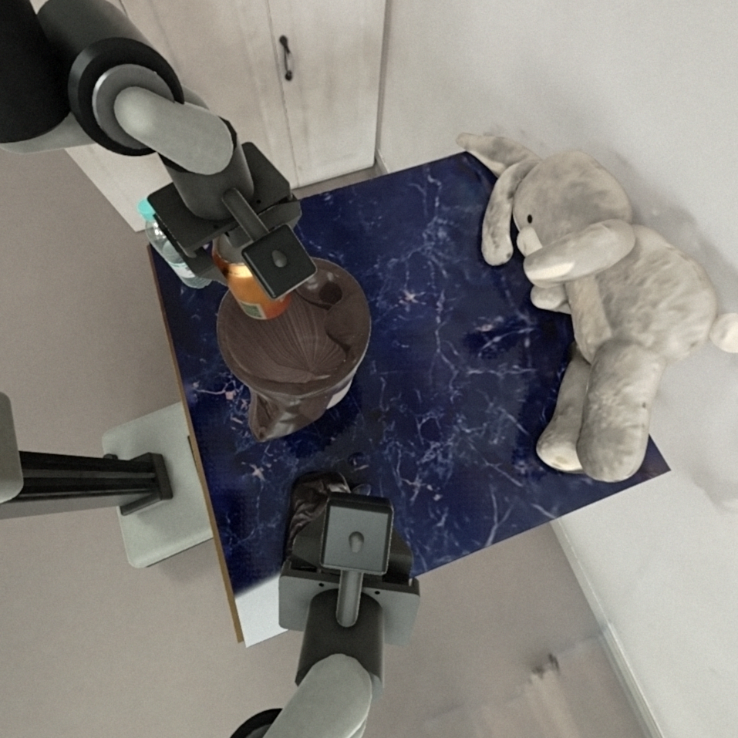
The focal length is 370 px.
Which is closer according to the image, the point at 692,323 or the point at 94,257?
the point at 692,323

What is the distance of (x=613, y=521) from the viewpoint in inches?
42.23

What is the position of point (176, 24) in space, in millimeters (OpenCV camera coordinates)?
(-574, -1015, 1054)

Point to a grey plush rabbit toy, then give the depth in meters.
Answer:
(619, 329), 0.599 meters

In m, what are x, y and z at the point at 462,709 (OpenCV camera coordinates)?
(0.297, 1.111, 1.220)

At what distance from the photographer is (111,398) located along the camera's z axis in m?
1.44

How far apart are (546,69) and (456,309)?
0.53 m

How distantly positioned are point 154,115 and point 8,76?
0.184 feet

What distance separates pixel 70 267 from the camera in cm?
159.8

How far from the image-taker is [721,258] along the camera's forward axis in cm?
60.3

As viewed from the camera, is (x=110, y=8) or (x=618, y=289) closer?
(x=110, y=8)

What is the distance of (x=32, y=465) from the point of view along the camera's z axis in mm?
691

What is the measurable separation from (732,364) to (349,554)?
2.459ft

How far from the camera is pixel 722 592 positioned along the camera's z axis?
32.00 inches

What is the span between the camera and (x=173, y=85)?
195 mm

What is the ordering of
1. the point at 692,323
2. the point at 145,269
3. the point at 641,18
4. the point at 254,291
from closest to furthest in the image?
1. the point at 254,291
2. the point at 692,323
3. the point at 641,18
4. the point at 145,269

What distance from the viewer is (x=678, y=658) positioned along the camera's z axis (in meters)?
1.01

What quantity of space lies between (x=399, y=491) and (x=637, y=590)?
90.1 cm
